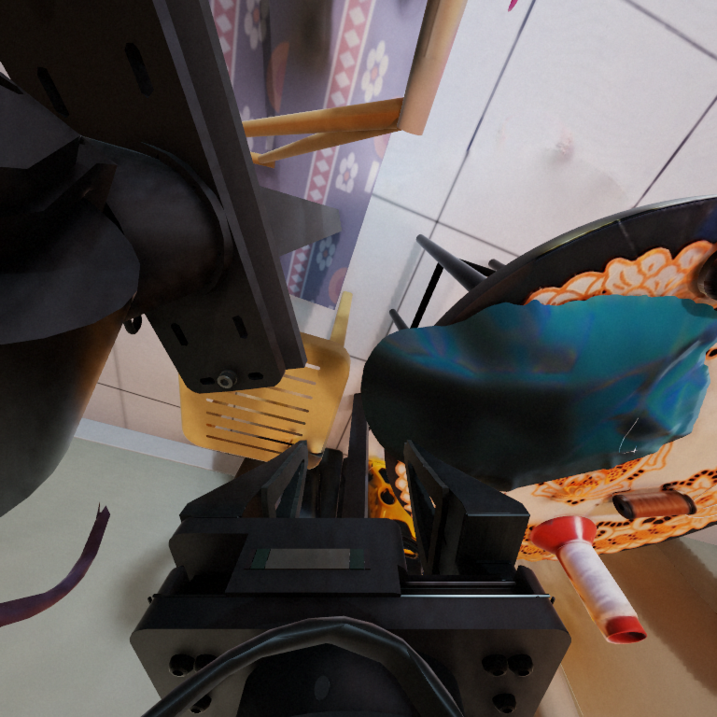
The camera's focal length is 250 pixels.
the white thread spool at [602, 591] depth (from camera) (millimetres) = 252
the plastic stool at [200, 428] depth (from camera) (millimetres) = 589
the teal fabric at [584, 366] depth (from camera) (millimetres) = 195
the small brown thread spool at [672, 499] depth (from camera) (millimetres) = 256
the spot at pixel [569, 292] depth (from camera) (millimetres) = 177
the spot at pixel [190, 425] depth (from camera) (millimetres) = 586
